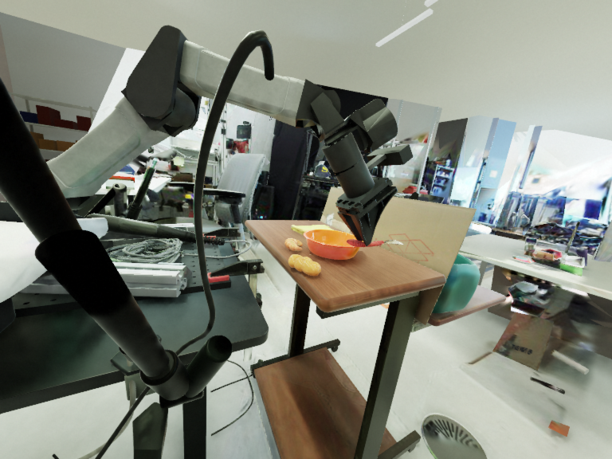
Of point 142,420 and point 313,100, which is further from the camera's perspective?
point 313,100

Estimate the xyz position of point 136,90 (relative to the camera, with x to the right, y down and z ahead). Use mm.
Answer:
(-242, -199, 304)

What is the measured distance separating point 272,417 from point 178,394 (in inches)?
33.70

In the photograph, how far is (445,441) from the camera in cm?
84.5

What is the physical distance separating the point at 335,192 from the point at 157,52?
0.749 m

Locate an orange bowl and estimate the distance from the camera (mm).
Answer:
(327, 241), 639 mm

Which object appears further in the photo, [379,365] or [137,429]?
[379,365]

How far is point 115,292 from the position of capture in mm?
86

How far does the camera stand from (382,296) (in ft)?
1.304

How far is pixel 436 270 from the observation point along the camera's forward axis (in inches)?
21.13

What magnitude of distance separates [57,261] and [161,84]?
0.347 metres

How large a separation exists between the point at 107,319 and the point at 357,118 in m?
0.373

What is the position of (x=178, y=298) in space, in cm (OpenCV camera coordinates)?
(-21.4, 11.6, 35.9)

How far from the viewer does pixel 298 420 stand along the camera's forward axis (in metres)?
0.804

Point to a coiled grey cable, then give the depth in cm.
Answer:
[152,257], 42.1 cm

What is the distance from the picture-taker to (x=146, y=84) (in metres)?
0.303

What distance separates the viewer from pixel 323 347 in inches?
46.01

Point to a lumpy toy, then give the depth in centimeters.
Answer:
[312, 270], 41.0 centimeters

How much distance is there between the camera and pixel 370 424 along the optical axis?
23.25 inches

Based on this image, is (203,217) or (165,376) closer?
(165,376)
